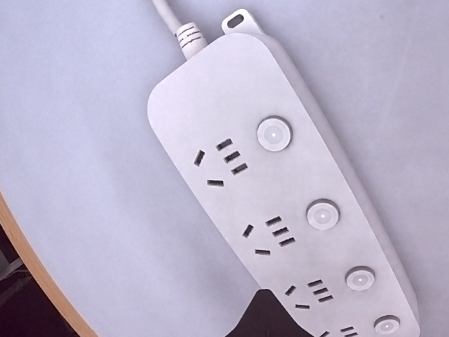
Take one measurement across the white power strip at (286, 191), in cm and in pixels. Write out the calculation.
Actual size ~ 7.1 cm
Opposite edges: (220, 232), (346, 154)
Size in the image = sqrt((346 - 220)**2 + (232 - 154)**2) = 148 px
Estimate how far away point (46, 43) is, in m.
0.18
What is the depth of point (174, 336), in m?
0.23
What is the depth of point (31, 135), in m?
0.21
